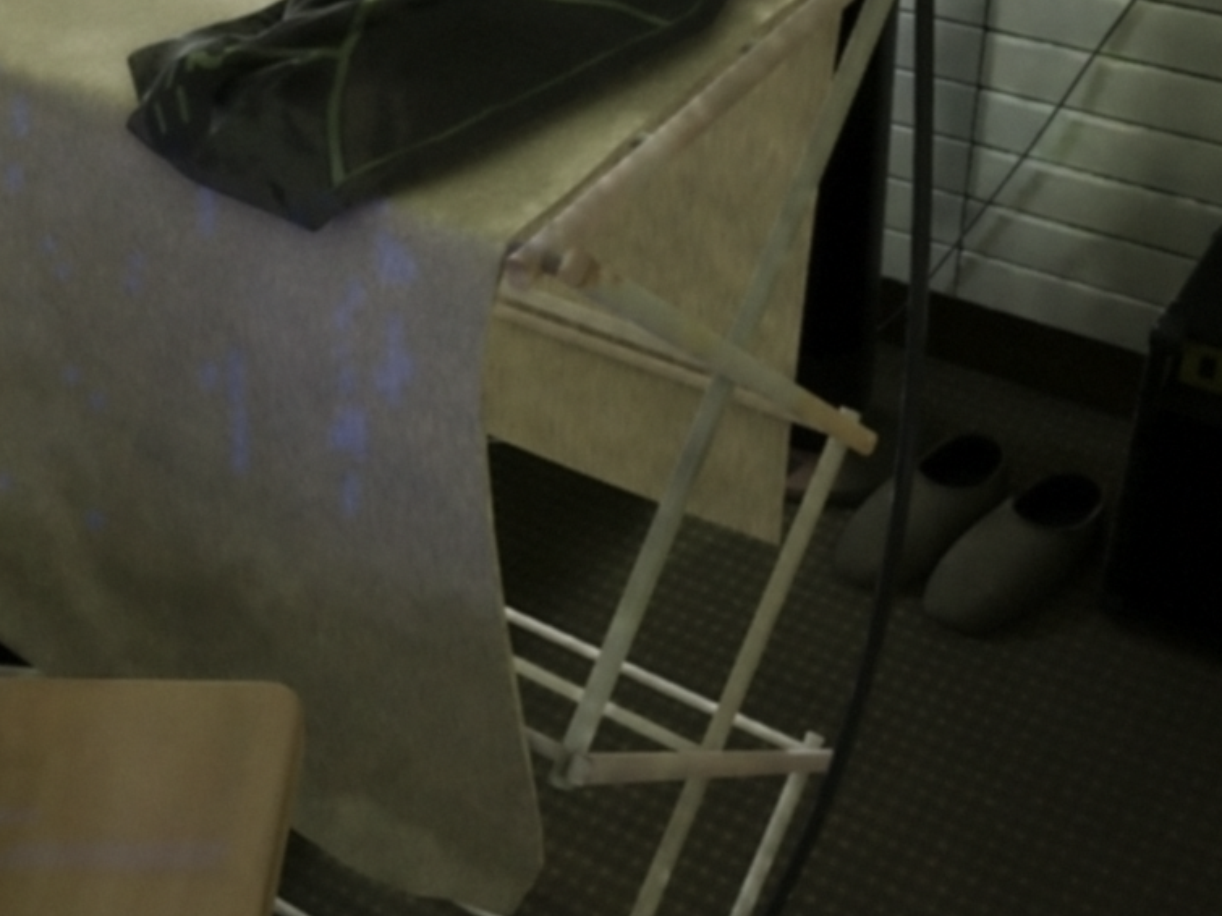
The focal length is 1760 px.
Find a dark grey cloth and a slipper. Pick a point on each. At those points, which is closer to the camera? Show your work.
Dark grey cloth: pixel (322, 117), depth ≈ 84.3 cm
Slipper: pixel (997, 567), depth ≈ 195.5 cm
Comparison: 84.3 < 195.5
Closer to the camera: dark grey cloth
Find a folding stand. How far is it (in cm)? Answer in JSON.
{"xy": [648, 162], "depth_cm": 84.6}
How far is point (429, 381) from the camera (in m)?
0.866
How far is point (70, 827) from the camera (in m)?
0.728
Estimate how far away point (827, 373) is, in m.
2.083
